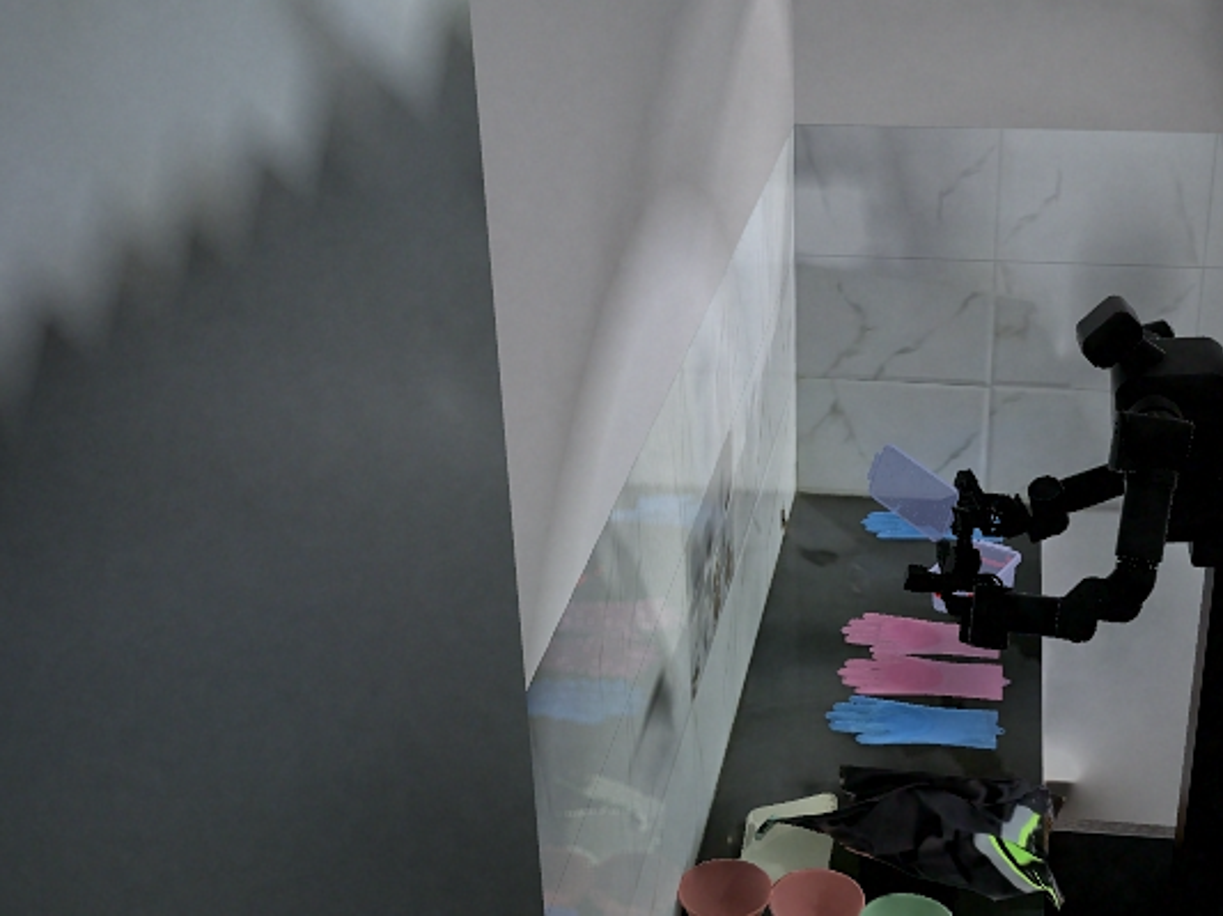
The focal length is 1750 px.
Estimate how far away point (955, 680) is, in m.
3.48
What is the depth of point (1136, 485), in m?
3.13
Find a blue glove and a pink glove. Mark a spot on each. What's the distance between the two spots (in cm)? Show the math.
Blue glove: at (964, 724), depth ~ 334.3 cm
Pink glove: at (900, 673), depth ~ 349.2 cm
Gap across the image ~ 13.3 cm
Depth gap = 349.2 - 334.3 = 14.9 cm
Straight-line distance = sqrt(gap across the image**2 + depth gap**2) = sqrt(13.3**2 + 14.9**2) = 20.0 cm
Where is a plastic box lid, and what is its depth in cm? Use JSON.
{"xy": [925, 492], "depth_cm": 363.9}
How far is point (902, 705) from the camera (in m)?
3.39
